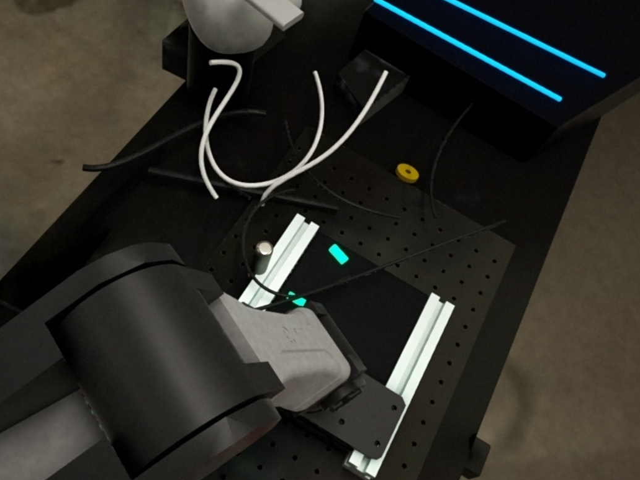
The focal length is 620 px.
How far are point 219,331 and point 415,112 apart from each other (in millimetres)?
673

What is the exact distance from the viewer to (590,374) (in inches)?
65.98

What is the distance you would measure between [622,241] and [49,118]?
170.2cm

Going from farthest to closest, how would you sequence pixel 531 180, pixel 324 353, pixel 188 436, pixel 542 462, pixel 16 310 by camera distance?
pixel 542 462 → pixel 531 180 → pixel 16 310 → pixel 324 353 → pixel 188 436

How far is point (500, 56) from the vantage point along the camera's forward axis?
2.733 ft

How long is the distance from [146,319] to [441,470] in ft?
1.63

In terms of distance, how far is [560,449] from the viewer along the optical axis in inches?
61.34

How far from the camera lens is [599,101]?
839 mm

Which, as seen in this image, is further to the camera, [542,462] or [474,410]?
[542,462]

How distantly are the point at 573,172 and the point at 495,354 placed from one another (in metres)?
0.32

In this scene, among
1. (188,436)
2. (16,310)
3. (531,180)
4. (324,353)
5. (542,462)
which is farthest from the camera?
(542,462)

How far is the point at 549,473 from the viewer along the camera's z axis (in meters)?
1.52

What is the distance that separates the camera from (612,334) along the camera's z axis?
1.75 m

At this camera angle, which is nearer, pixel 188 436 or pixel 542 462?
pixel 188 436

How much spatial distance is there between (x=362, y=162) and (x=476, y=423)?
342mm

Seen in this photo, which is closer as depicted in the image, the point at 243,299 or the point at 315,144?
the point at 243,299

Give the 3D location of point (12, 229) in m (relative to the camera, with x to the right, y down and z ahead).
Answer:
(-0.752, -0.026, 1.505)

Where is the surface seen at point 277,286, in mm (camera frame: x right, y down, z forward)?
(-46, 49, 657)

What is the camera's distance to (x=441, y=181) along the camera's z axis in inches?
32.37

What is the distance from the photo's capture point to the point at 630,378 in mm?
1698

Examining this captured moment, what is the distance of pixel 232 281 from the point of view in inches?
27.00

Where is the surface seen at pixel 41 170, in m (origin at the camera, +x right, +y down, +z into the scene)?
(-0.720, -0.179, 1.595)

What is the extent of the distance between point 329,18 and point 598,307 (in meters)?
1.27
